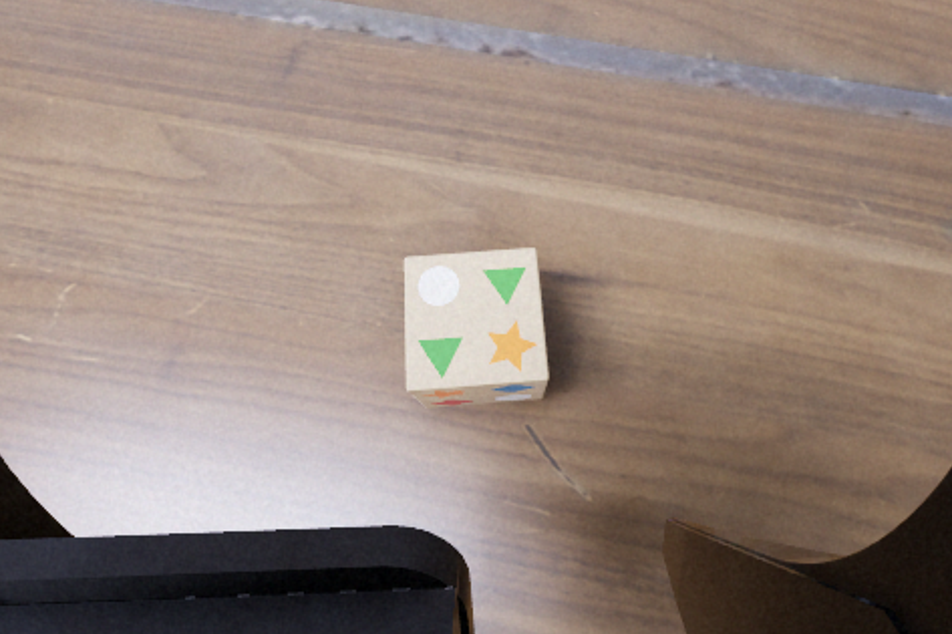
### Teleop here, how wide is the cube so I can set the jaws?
Best guess: 48mm.

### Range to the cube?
Depth: 219mm.

